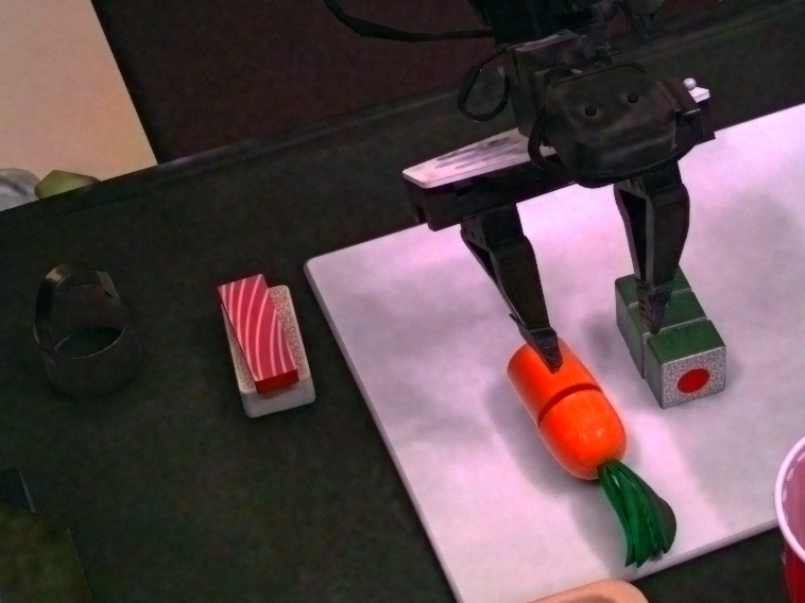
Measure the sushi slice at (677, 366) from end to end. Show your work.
Actual size: about 4.6 cm
Endpoints: (646, 376), (726, 352)
Size in pixels = sqrt((726 - 646)^2 + (376 - 352)^2) = 84 px
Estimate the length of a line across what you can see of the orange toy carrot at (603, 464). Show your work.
Actual size: about 8.9 cm
Endpoints: (561, 399), (657, 546)
Size in pixels = sqrt((657 - 561)^2 + (546 - 399)^2) = 176 px
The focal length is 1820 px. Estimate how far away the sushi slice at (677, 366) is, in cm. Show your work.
Distance = focal length * actual size / size in pixels = 1820 * 4.6 / 84 = 99.7 cm
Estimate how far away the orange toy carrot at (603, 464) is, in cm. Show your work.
Distance = focal length * actual size / size in pixels = 1820 * 8.9 / 176 = 92.0 cm
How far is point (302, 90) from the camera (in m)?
1.420
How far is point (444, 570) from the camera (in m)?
0.911
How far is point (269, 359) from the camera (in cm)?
97.0
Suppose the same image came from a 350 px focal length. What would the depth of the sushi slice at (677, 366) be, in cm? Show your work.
Distance = focal length * actual size / size in pixels = 350 * 4.6 / 84 = 19.2 cm
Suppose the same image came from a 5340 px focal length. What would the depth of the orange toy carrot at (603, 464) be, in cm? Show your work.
Distance = focal length * actual size / size in pixels = 5340 * 8.9 / 176 = 270.0 cm
